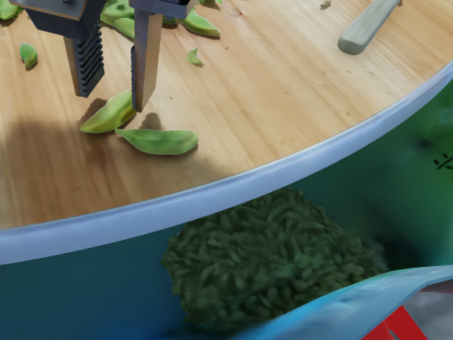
(1) How long is the green pod at (154, 141), as best you can tell? Round it.
Solution: 4cm
(2) In three-dimensional space, how far apart are the small single pod at (26, 51) and the green pod at (154, 141)? Round it.
Solution: 11cm
(3) What depth does the camera see the green pod at (154, 141) at? Round it.
Solution: 23cm
(4) closer one? the small knife at (379, 13) / the pod at (119, 106)
Solution: the pod
